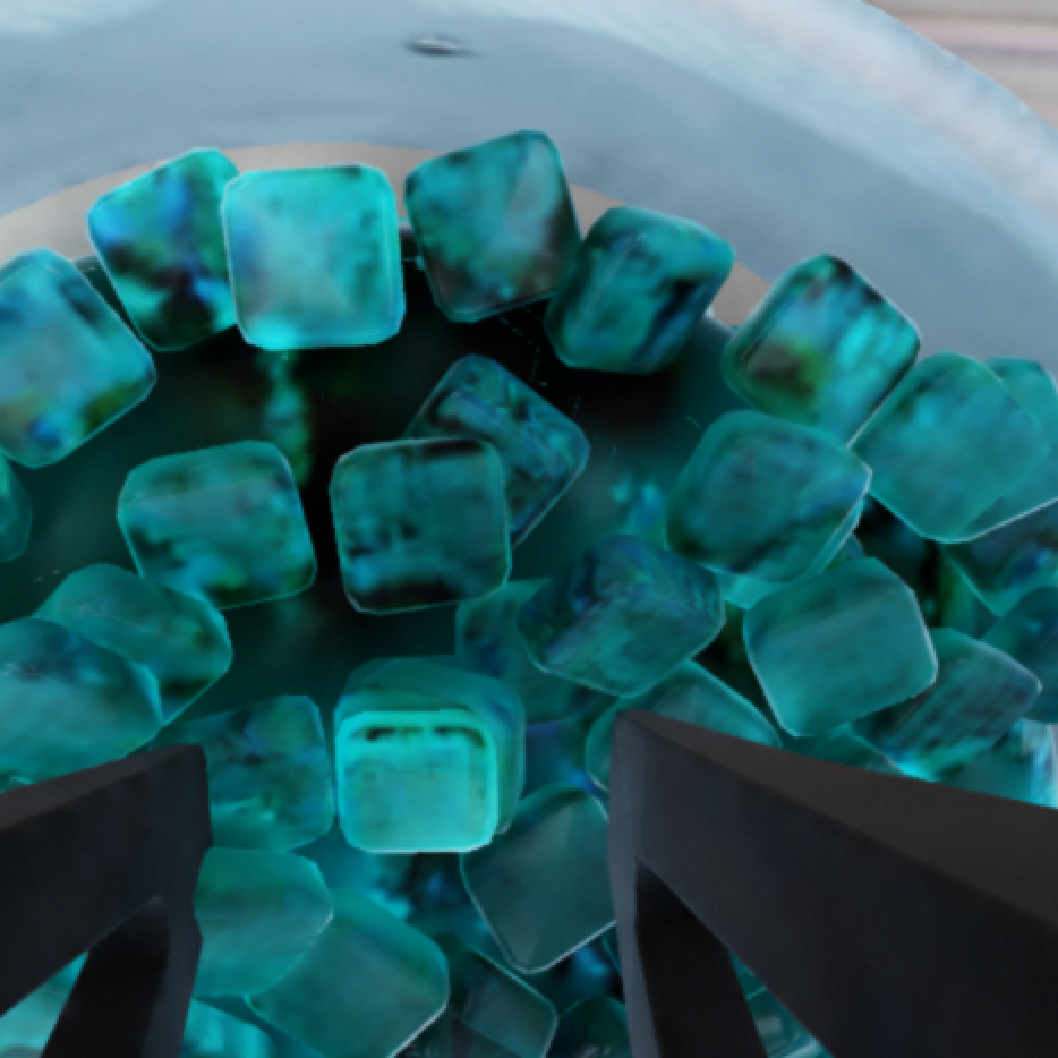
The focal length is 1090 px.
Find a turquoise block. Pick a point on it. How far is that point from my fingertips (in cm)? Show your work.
Where the fingertips would meet: pixel (410, 793), depth ≈ 9.7 cm
Turquoise block: pixel (411, 773), depth ≈ 10.2 cm
Forward = object depth - fingertip depth = 10.2 - 9.7 = 0.5 cm
Right of the fingertips ≈ 0.0 cm
Down from the fingertips ≈ -0.1 cm
Total distance = √(forward² + right² + down²) = √(0.5² + 0.0² + (-0.1)²) = 0.5 cm
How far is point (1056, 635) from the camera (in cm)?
11.8
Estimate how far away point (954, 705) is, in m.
0.113
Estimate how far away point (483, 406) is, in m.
0.101
